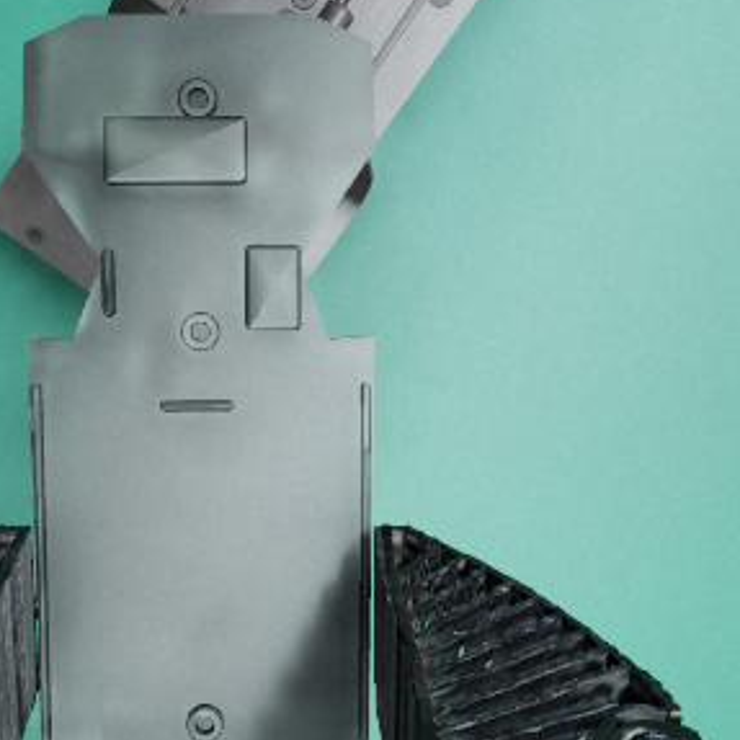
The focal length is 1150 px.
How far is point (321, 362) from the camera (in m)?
0.15
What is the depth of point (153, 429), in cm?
15.5
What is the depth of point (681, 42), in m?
0.30
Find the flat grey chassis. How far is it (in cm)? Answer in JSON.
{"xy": [184, 400], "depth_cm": 15.4}
